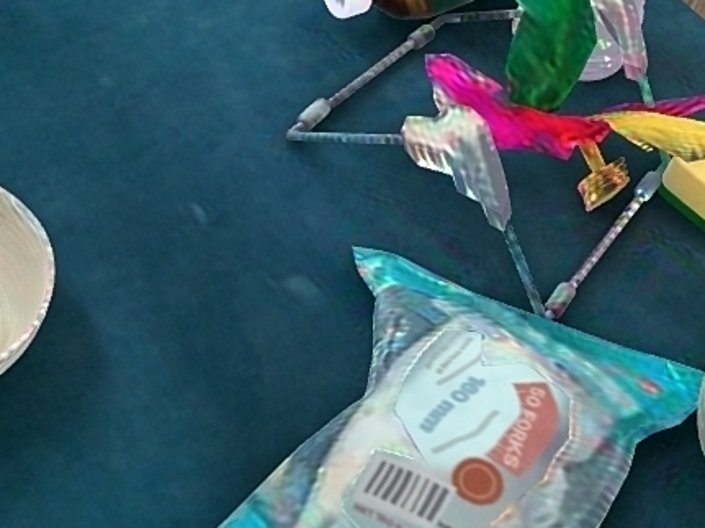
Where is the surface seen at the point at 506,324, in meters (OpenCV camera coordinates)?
(0.079, 0.031, 0.702)

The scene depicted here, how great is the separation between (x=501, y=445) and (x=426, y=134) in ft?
0.55

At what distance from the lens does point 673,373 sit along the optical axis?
704 millimetres

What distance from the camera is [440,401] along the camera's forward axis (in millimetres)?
632

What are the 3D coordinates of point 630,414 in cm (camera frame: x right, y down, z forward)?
(13.7, 7.4, 67.1)

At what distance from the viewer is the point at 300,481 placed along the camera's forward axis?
2.000ft

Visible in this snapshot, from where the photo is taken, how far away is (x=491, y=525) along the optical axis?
0.61m

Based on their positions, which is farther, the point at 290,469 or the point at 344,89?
the point at 344,89

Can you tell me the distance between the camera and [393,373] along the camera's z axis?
2.119 feet

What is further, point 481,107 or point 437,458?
point 481,107

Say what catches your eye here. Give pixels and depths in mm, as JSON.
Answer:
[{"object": "colourful toy", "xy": [545, 69], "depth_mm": 752}]

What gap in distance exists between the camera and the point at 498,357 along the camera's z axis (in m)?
0.67

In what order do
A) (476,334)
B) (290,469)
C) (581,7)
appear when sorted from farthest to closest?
(581,7) → (476,334) → (290,469)

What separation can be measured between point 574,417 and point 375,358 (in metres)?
0.10

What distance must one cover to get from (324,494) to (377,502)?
0.92 inches

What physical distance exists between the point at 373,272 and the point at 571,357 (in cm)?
11.0

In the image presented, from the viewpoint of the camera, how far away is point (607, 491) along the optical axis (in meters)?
0.64

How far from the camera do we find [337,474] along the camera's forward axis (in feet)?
2.00
